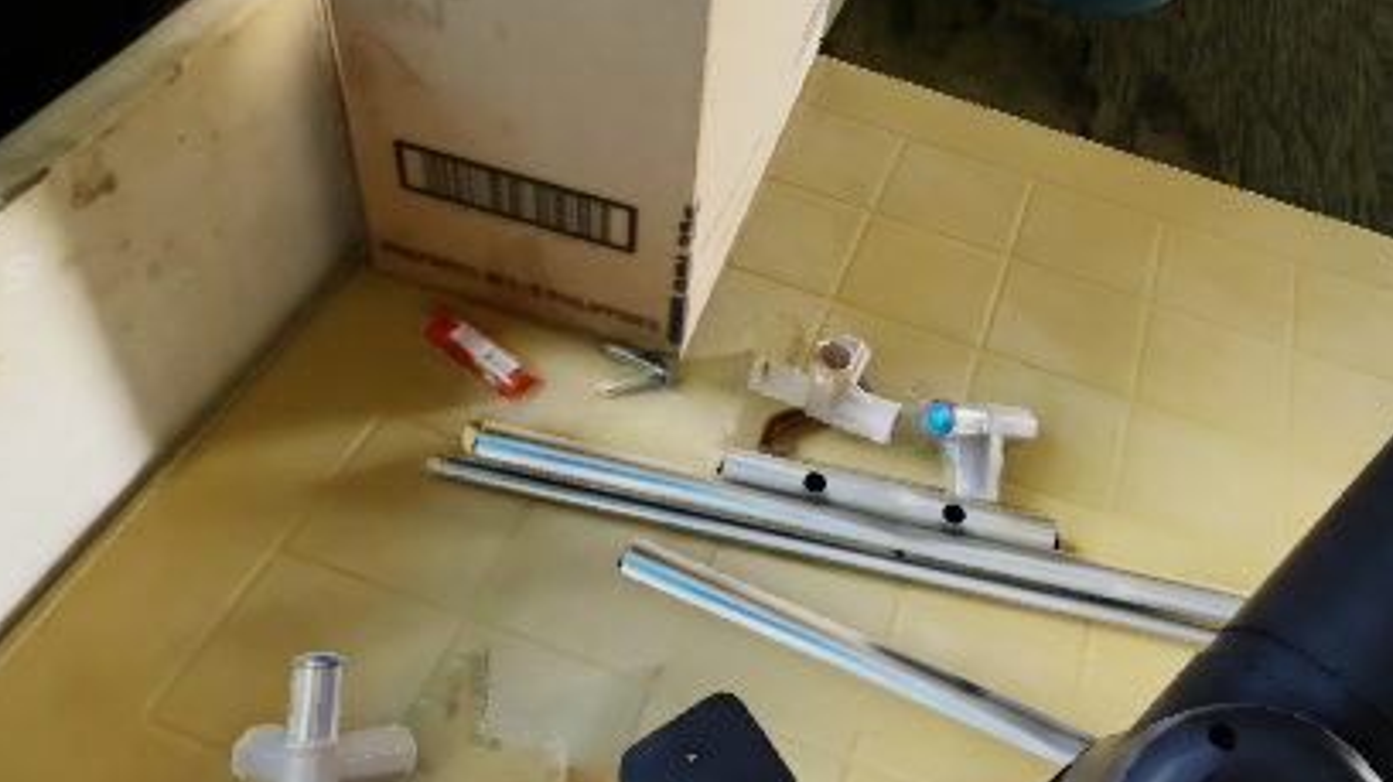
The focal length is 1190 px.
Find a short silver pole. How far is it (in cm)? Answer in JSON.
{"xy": [1029, 531], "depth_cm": 70.5}
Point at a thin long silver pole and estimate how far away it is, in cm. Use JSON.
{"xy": [554, 483], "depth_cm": 69.0}
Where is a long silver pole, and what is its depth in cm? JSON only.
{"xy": [831, 650], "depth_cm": 63.8}
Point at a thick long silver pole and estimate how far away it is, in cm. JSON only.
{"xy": [875, 524], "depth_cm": 69.3}
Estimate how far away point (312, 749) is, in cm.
53.0
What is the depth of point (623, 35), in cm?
60.1
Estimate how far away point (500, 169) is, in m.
0.690
